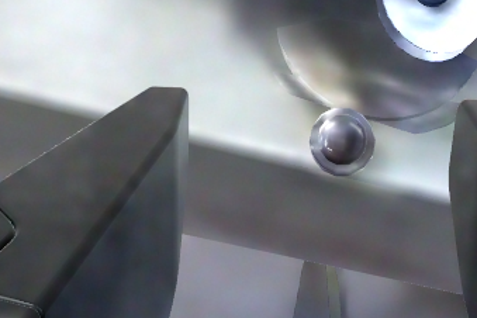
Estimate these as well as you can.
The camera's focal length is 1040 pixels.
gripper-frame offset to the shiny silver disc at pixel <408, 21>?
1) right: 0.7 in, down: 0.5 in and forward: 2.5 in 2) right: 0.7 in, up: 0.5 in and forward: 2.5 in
1)
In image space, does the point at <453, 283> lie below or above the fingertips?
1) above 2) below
2)
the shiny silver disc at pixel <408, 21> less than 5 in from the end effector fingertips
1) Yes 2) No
1)
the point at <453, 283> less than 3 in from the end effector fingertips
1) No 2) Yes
1)
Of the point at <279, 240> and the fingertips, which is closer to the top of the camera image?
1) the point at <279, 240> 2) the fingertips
2)
